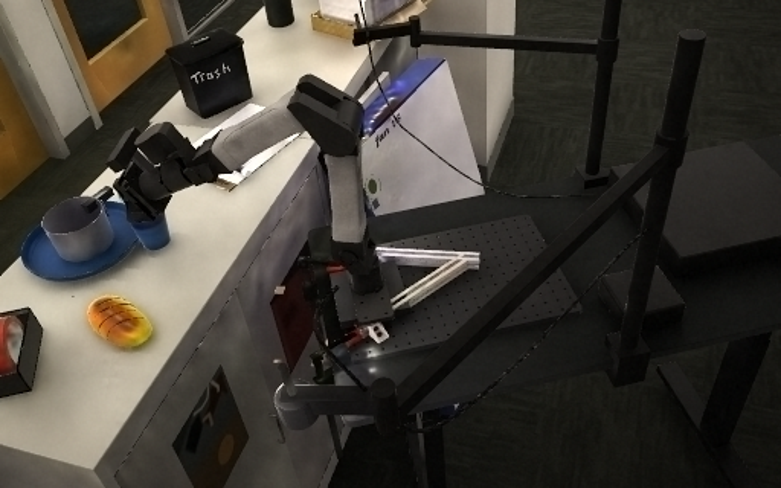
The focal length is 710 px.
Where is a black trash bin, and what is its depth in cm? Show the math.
Position in the image: (205, 64)
Endpoints: (199, 35), (228, 108)
Apparent span = sqrt((228 - 199)**2 + (108 - 35)**2) = 79 px
True span ~ 19.6 cm
Depth = focal length * true span / apparent span = 710 * 19.6 / 79 = 176.2 cm
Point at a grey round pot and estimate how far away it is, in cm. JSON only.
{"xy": [84, 234], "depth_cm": 141.7}
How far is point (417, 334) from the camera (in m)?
1.363
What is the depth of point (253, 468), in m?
1.666
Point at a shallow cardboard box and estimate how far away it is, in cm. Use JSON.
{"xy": [319, 23], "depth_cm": 215.3}
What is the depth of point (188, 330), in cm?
130.0
